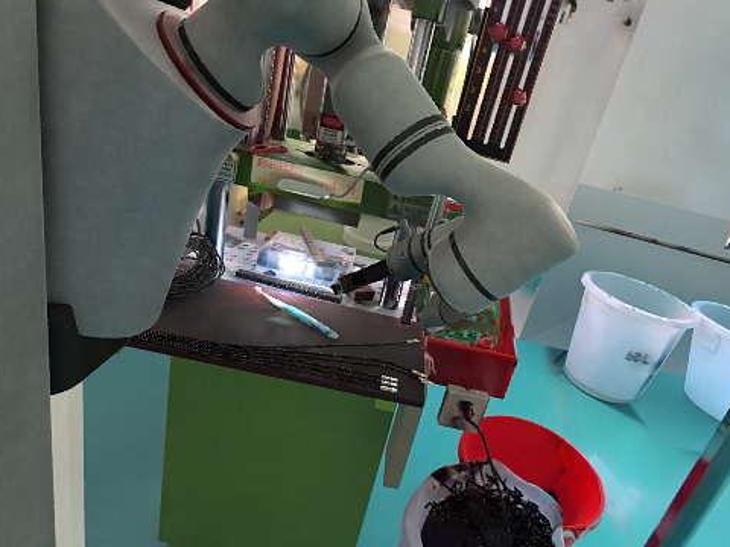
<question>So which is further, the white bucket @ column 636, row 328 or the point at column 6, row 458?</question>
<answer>The white bucket @ column 636, row 328</answer>
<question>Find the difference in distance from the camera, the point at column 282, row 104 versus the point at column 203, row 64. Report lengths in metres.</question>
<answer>0.623 m</answer>
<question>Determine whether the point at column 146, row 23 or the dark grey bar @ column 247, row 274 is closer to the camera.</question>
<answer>The point at column 146, row 23</answer>
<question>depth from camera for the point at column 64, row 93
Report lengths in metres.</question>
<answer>0.334 m</answer>
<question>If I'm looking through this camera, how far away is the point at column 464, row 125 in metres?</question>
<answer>0.803 m</answer>
